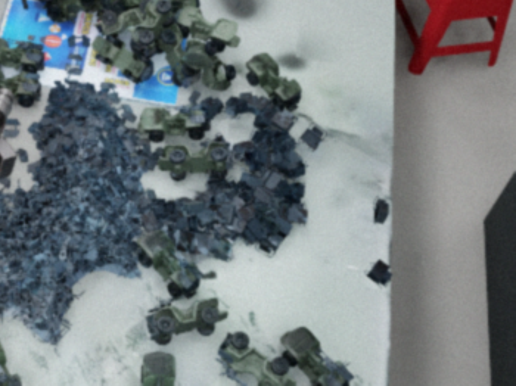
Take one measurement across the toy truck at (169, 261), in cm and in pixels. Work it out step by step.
Real span ≈ 19.3 cm
Edge pixels: (143, 235), (197, 289)
Span in the image = √((197 - 143)² + (289 - 235)²) = 76 px
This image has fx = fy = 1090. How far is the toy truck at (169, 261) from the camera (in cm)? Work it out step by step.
Depth = focal length · real span / span in the image = 1090 · 19.3 / 76 = 276.8 cm
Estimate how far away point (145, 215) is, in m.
2.849
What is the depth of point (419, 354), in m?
3.517
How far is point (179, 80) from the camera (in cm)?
313.2
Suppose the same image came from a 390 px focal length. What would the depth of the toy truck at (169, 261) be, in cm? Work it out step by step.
Depth = focal length · real span / span in the image = 390 · 19.3 / 76 = 99.0 cm
